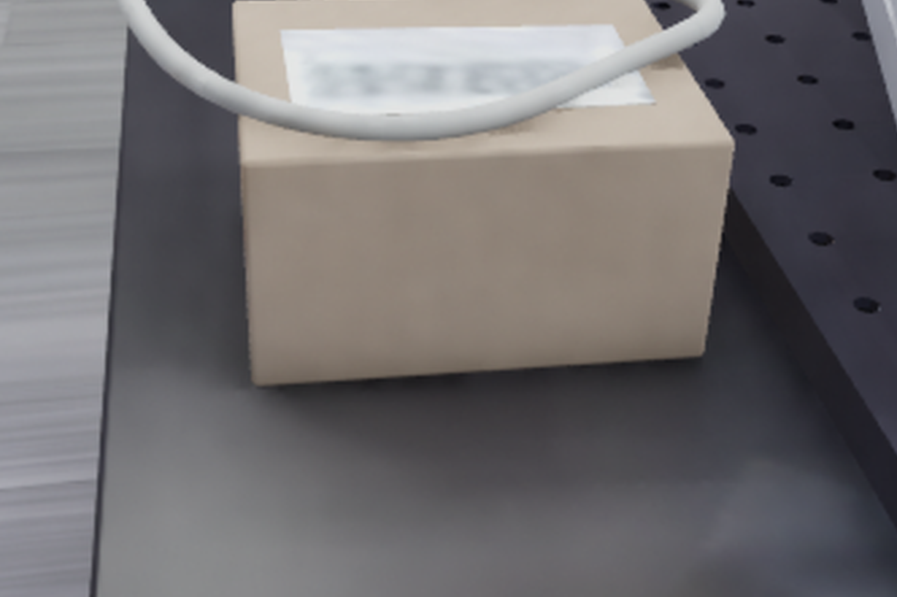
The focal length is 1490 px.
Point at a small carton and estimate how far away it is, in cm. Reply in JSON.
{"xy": [509, 247], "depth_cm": 28.2}
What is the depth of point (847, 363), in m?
0.284
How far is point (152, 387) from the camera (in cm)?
29.0
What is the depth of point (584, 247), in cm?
28.4
